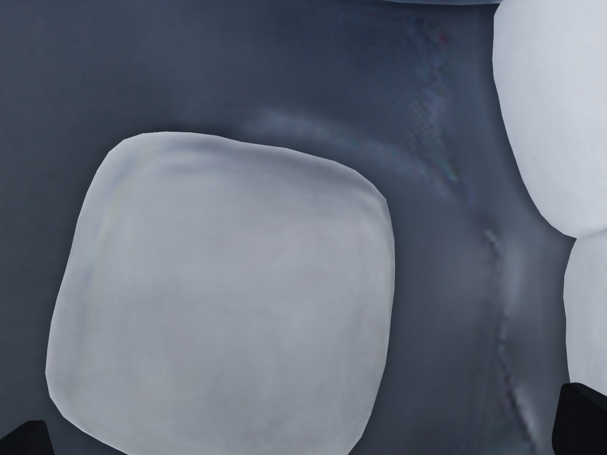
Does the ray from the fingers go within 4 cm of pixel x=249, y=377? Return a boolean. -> True
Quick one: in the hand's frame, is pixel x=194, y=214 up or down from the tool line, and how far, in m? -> In the gripper's frame, the vertical correction needed to align with pixel x=194, y=214 is 0.017 m up.
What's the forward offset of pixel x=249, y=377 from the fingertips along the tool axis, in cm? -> Around 3.5 cm forward.
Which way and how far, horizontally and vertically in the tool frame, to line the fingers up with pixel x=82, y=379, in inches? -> It's 2.0 in left and 0.7 in down in the gripper's frame.
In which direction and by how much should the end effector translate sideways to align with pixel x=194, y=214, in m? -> 0.024 m left, approximately.
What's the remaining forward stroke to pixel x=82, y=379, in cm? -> Approximately 3.7 cm.
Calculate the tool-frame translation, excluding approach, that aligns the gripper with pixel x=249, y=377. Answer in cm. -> Move 1.2 cm left and 1.6 cm down.
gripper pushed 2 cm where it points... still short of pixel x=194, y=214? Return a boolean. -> True
